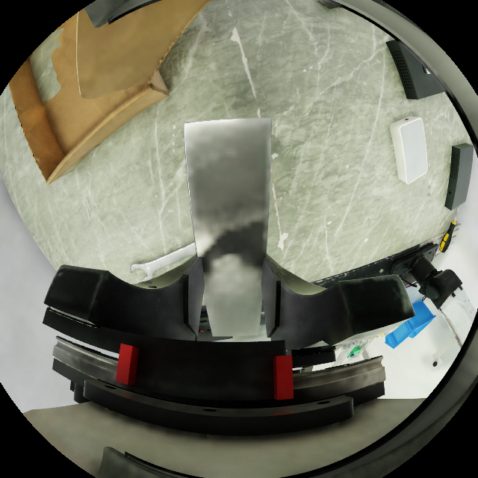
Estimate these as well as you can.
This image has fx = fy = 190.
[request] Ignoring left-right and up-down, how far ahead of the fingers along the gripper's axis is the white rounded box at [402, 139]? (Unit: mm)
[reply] 147mm
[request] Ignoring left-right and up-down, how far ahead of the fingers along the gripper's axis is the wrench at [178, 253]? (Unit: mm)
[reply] 80mm
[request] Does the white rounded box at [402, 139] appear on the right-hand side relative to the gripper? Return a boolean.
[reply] True
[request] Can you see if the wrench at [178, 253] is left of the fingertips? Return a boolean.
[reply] True
